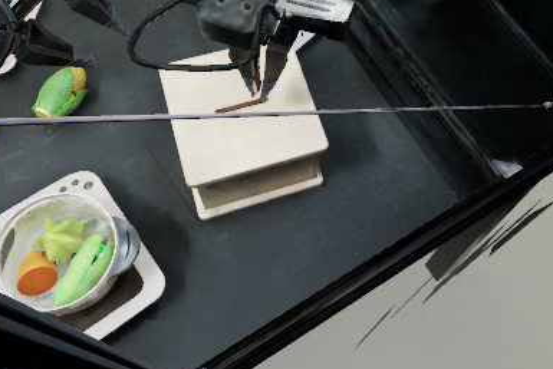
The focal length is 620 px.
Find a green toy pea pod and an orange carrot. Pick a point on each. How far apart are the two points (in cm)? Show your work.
Green toy pea pod: at (81, 264), depth ~ 61.3 cm
Orange carrot: at (36, 270), depth ~ 61.0 cm
Gap across the image ~ 4.3 cm
Depth gap = 61.3 - 61.0 = 0.3 cm
Total distance = sqrt(gap across the image**2 + depth gap**2) = sqrt(4.3**2 + 0.3**2) = 4.3 cm
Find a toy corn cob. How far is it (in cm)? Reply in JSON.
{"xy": [53, 91], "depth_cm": 72.7}
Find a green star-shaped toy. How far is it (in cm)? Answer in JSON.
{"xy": [56, 250], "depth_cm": 61.9}
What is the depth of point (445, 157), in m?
0.783
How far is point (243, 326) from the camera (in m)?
0.669
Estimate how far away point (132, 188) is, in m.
0.728
